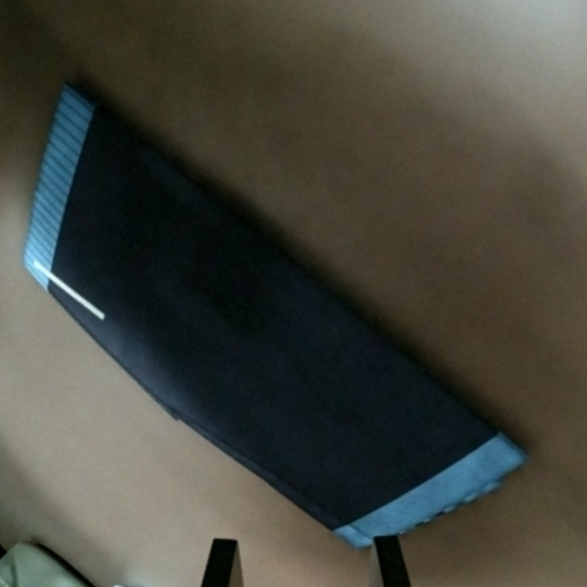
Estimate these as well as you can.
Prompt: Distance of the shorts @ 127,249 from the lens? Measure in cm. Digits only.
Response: 22.8

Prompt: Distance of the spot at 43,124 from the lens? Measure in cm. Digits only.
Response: 24.0

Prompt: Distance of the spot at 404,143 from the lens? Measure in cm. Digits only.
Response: 16.6

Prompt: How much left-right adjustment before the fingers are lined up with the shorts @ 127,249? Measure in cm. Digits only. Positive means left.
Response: 9.5

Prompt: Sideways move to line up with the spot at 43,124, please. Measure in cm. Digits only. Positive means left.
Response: 16.3

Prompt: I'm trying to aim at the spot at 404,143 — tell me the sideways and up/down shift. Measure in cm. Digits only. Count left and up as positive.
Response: [-4.0, 12.6]

